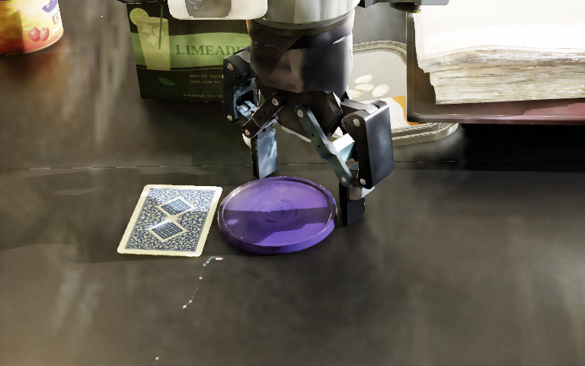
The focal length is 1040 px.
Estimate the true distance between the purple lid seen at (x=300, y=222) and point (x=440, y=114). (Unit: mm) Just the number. 149
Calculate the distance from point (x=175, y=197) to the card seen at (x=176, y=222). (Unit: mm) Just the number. 33
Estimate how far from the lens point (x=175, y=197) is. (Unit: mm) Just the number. 819
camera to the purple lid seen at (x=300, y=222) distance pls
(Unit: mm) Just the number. 777
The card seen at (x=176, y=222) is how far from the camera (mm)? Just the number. 792
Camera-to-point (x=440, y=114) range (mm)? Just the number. 828
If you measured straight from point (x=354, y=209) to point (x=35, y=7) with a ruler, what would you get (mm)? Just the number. 432
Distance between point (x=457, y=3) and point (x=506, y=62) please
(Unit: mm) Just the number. 109
